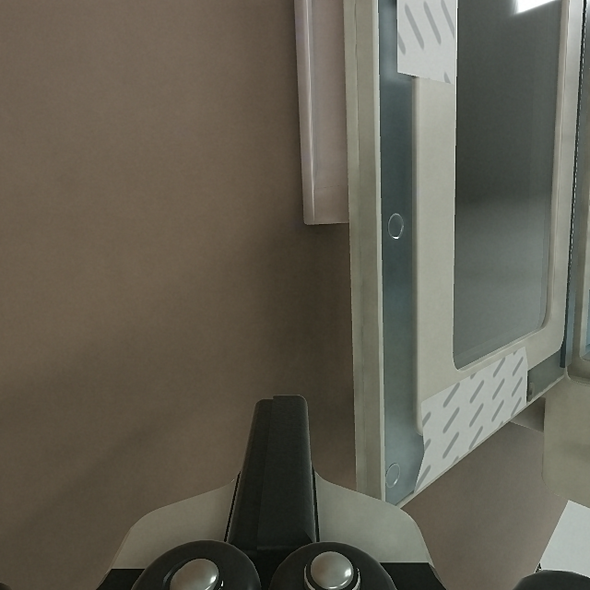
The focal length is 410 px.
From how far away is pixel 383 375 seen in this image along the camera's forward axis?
10.7 cm

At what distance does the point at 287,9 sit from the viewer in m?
0.13

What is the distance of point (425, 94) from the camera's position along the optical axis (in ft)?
0.35

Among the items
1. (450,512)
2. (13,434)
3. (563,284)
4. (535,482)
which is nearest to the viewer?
(13,434)

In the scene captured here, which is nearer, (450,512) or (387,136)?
(387,136)

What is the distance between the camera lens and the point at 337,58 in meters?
0.12

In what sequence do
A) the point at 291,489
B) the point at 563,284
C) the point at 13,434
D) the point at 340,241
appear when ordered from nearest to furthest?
the point at 291,489
the point at 13,434
the point at 340,241
the point at 563,284

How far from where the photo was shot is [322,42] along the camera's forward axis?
0.404 feet

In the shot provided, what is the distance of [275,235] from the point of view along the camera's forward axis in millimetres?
131

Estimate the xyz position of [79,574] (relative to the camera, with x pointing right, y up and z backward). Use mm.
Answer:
(-53, -69, -102)

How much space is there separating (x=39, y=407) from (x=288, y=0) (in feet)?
0.43

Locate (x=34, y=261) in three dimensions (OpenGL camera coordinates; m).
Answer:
(-0.056, 0.007, -0.090)

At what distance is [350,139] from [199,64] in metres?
0.05

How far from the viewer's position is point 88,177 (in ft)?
0.31

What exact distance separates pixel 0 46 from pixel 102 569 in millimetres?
122

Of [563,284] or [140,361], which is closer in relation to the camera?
[140,361]

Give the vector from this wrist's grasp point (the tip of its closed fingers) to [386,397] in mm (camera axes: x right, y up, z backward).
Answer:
(27, 2, -27)

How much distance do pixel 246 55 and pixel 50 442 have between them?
0.11 m

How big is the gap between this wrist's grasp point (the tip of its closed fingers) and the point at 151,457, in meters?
0.05

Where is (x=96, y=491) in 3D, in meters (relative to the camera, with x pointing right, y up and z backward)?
(-0.049, -0.049, -0.103)

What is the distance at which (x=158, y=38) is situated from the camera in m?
0.10

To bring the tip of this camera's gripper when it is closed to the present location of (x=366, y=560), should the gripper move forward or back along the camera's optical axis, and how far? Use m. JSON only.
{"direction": "back", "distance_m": 0.044}

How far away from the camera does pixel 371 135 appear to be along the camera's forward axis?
97 millimetres

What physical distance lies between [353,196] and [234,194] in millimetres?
36

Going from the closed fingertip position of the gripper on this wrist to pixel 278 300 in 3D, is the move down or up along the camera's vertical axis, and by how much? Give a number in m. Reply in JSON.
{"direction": "up", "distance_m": 0.028}

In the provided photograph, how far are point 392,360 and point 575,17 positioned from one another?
0.560 ft

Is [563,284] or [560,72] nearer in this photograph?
[560,72]
